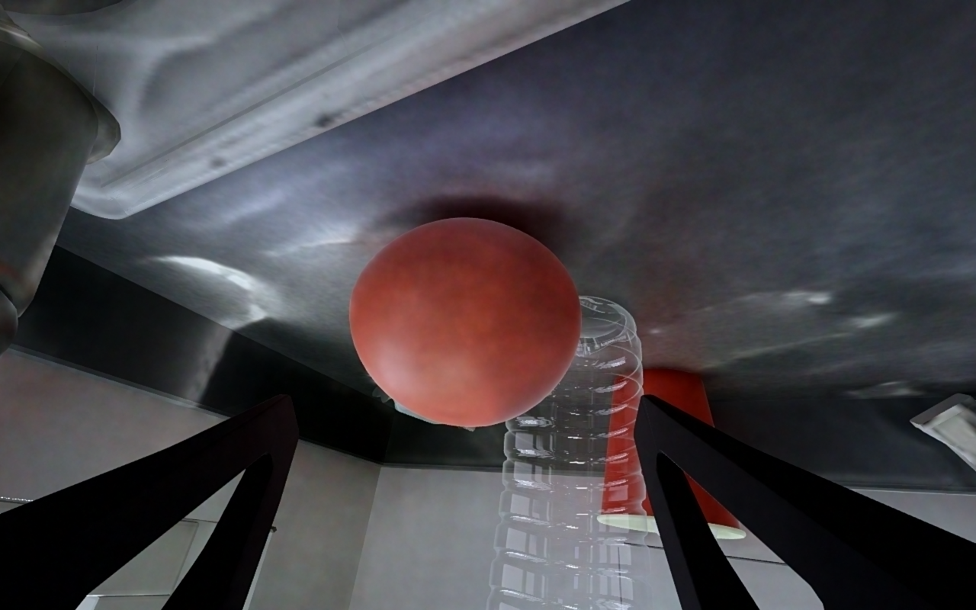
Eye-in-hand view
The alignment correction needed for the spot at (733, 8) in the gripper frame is 2.3 in to the right and 3.6 in up.
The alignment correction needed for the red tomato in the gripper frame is 0.2 in to the left and 0.7 in up.
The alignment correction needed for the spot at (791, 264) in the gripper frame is 4.7 in to the right and 0.7 in up.
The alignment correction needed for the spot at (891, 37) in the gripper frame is 3.6 in to the right and 3.4 in up.
